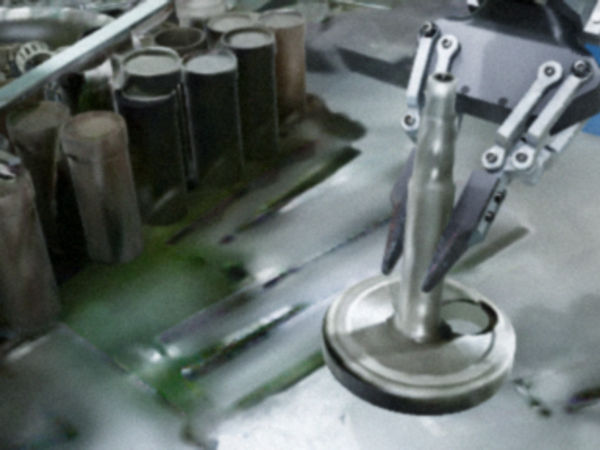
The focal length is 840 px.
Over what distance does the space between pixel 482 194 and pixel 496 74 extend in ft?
0.193

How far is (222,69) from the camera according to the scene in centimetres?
58.0

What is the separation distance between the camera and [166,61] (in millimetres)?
568

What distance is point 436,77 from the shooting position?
34.7 cm

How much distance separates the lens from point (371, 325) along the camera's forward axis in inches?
16.71

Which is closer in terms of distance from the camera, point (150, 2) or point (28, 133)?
point (28, 133)

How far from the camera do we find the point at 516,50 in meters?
0.390

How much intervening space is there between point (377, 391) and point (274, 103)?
30.9cm

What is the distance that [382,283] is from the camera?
453mm

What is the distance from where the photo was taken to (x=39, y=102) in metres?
0.547

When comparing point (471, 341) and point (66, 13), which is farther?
point (66, 13)

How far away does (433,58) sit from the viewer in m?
0.407

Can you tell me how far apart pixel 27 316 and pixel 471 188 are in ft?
0.921

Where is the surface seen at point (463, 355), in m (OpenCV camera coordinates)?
(0.079, 0.063, 0.406)

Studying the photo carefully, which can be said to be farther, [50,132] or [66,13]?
[66,13]

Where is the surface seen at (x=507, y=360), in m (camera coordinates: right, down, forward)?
(0.099, 0.065, 0.402)

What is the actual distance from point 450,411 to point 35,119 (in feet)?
1.041
